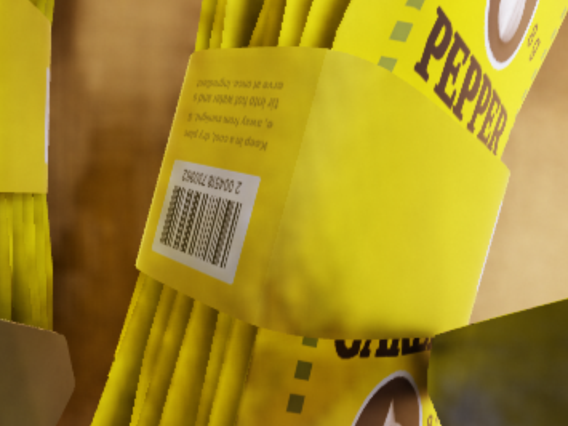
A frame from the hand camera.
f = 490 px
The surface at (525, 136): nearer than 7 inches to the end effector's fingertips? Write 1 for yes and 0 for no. 1
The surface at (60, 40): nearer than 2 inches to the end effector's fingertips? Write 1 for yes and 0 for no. 0
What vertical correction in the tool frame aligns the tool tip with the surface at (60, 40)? up 1.9 inches
